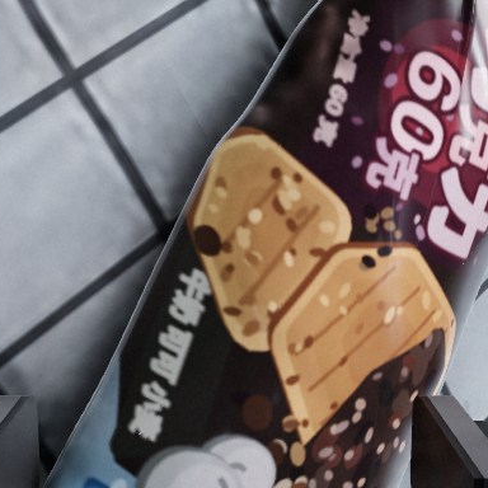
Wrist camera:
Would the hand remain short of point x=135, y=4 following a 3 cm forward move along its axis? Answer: Nope
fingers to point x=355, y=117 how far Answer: 7.0 cm
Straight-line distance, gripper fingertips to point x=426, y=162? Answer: 7.0 cm
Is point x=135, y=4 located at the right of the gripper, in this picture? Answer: Nope
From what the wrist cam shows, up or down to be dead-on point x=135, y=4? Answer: Up
